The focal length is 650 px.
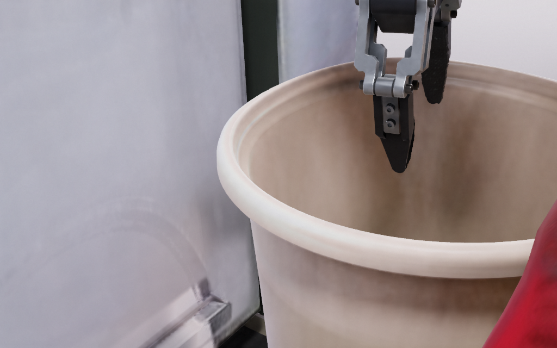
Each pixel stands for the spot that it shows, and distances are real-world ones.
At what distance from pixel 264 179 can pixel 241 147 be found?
4.6 cm

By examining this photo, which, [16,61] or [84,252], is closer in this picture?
[16,61]

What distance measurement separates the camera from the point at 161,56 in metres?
0.61

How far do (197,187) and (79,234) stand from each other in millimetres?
155

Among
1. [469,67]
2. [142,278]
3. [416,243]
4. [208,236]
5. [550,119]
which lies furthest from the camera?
[208,236]

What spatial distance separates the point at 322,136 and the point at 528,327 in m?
0.34

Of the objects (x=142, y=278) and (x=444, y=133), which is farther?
(x=142, y=278)

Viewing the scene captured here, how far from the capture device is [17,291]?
0.55m

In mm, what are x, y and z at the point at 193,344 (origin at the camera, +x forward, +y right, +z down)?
(770, -100, 203)

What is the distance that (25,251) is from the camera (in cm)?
54.2

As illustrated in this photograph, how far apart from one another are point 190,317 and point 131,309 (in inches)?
4.35

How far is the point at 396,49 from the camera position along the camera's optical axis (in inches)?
83.62

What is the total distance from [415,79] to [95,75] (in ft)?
0.88

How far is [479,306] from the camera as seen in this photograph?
1.061ft

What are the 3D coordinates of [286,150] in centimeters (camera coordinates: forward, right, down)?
(49.2, 0.6, -1.8)

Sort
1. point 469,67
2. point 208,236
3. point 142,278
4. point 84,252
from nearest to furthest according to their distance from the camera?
point 469,67 → point 84,252 → point 142,278 → point 208,236

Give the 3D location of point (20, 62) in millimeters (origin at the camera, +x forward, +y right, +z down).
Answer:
(495, -197, -85)

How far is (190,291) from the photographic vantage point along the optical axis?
739 millimetres

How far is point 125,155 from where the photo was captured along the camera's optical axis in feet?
1.99

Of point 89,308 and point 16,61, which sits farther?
point 89,308

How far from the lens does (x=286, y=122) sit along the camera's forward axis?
483 millimetres

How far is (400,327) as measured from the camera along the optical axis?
33.8cm

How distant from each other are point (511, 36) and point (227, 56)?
177.1 cm
